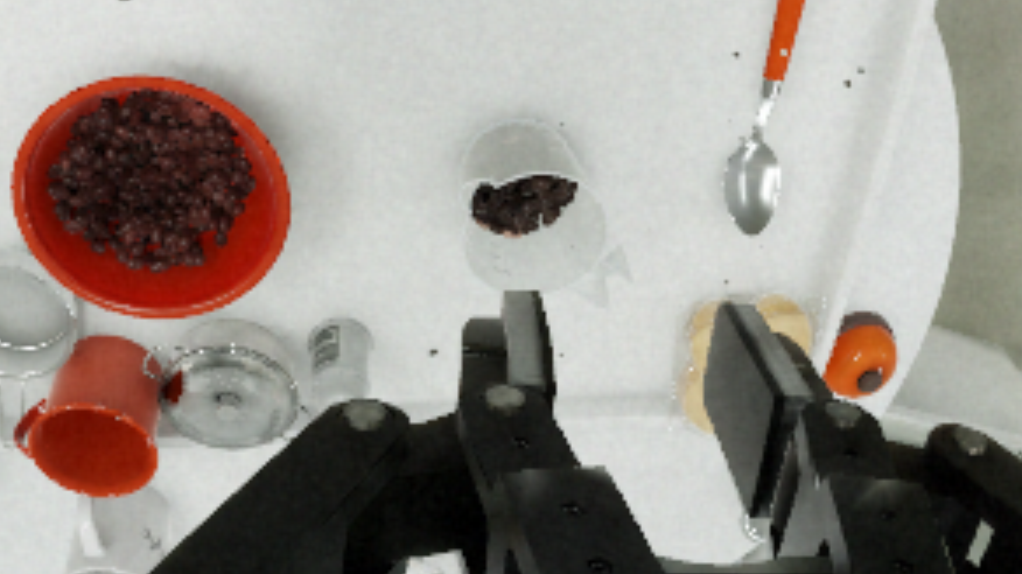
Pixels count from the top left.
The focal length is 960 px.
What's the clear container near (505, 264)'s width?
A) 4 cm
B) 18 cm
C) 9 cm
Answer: C
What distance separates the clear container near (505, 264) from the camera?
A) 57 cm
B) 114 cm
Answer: A
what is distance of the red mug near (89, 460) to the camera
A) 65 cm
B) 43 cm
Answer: A
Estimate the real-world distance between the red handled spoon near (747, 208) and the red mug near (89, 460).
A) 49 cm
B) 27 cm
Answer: A
